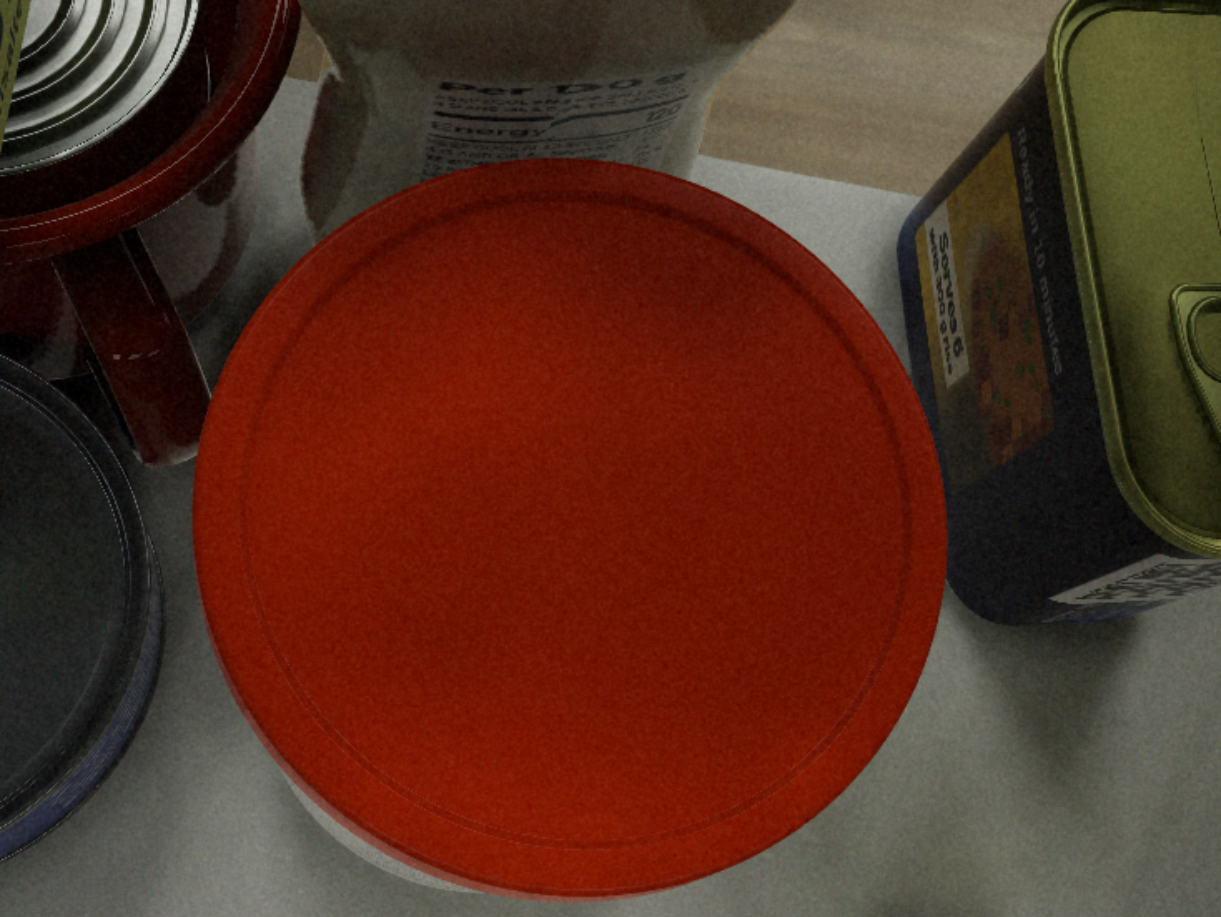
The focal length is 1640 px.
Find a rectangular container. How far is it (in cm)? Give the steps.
Pixel: (1088, 278)
Edge pixels: (1068, 0), (1205, 588)
Size in the image = sqrt((1205 - 1068)^2 + (588 - 0)^2) = 604 px
Physical size: about 10.2 cm
Depth = focal length * physical size / size in the image = 1640 * 10.2 / 604 = 27.7 cm
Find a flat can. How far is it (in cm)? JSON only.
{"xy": [90, 759], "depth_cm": 25.5}
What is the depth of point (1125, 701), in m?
0.326
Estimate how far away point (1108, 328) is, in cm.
25.9
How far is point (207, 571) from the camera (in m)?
0.178
